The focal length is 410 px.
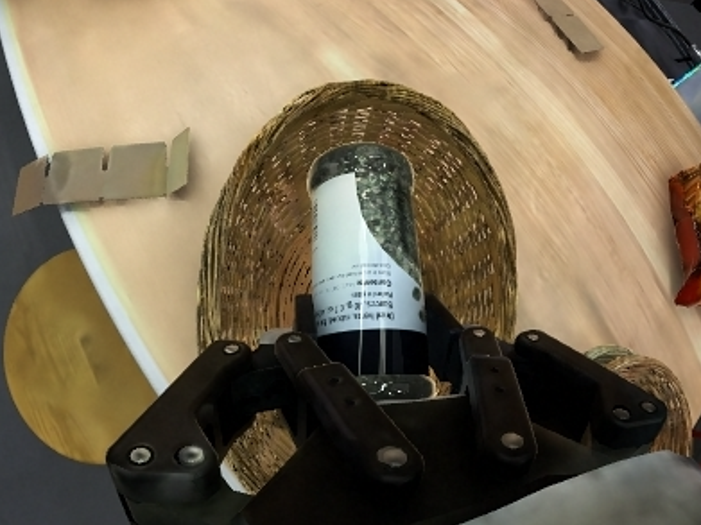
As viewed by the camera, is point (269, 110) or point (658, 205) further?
point (658, 205)

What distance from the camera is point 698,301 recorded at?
0.880 feet

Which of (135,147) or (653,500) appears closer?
(653,500)

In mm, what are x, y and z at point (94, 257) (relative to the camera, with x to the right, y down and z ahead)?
(-170, -2, 232)

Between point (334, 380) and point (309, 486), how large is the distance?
29 mm

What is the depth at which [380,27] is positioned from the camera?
0.298 m

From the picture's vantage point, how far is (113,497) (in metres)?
1.020

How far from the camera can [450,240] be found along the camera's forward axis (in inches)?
9.21

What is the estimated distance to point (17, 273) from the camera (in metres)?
1.129

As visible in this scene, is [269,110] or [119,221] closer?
[119,221]

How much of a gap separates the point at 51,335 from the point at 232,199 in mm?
506

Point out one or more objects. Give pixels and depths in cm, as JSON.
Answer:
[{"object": "brown strip", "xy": [142, 178], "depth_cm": 24.4}]

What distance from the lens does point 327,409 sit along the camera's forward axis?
0.271 feet

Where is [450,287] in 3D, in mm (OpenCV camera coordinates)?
(60, 15, 235)

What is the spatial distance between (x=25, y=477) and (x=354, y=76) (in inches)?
64.12

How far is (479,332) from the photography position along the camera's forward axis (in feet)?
0.416

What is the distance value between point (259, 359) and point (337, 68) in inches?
9.58

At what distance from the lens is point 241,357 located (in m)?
0.107
